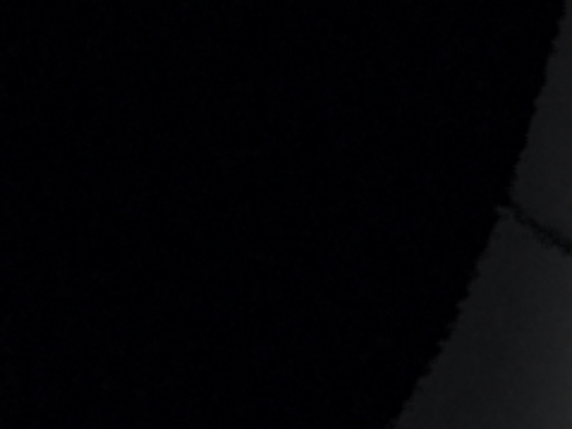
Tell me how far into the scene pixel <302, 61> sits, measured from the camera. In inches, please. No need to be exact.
4 inches.

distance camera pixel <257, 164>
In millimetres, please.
Estimated at 92 millimetres.

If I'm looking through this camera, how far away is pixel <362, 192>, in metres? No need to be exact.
Depth: 0.09 metres.

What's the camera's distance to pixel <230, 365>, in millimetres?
Close to 97 millimetres.

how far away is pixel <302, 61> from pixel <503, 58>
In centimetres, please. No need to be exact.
Looks like 1 centimetre.

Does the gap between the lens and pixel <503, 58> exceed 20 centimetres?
No

